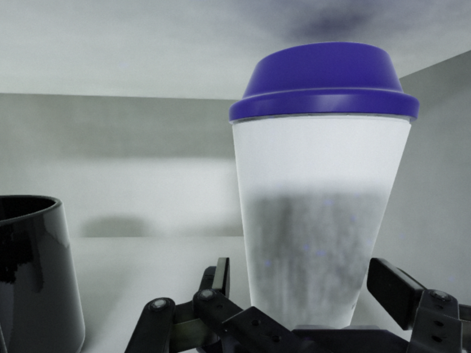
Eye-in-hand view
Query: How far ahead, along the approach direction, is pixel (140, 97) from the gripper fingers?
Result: 16.9 cm
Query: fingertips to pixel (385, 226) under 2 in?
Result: nope
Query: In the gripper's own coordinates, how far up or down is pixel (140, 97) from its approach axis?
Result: up by 13.6 cm
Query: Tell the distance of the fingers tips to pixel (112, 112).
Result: 28.1 cm
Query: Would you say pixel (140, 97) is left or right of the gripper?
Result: left
